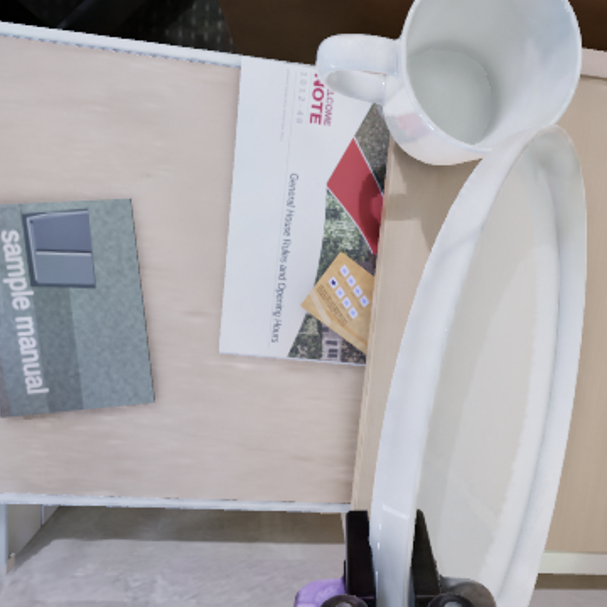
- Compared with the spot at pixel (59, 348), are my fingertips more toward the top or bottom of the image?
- The fingertips are closer to the bottom edge than the spot at pixel (59, 348).
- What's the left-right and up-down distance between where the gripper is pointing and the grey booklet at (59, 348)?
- Pointing the fingers straight at the grey booklet at (59, 348) calls for a shift of 22.4 cm to the left and 0.5 cm up.
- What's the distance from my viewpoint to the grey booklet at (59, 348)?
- The scene depth at the grey booklet at (59, 348) is 36.1 cm.
